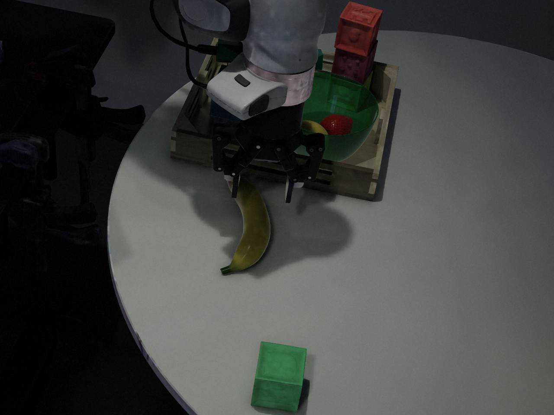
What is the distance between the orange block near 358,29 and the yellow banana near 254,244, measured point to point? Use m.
0.40
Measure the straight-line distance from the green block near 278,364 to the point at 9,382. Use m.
0.91
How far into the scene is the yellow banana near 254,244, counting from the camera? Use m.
1.26
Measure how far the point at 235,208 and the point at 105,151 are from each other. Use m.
1.26
